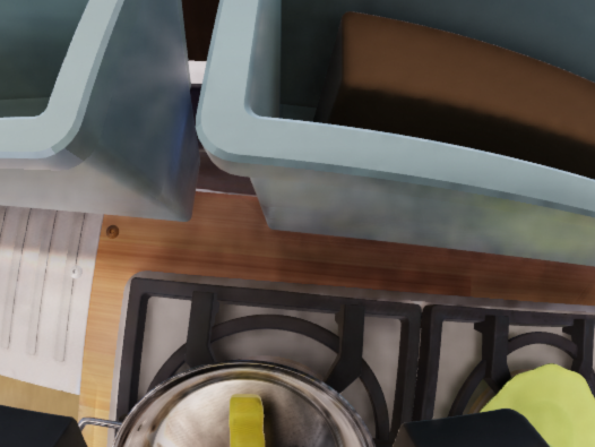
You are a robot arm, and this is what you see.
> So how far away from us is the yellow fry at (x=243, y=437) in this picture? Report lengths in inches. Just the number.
5.3
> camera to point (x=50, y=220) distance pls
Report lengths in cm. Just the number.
19.1
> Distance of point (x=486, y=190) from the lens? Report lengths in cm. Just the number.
3.6
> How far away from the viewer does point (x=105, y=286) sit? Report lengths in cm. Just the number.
18.7
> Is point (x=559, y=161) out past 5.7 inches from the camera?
no
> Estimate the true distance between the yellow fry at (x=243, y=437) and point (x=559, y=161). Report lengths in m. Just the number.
0.138
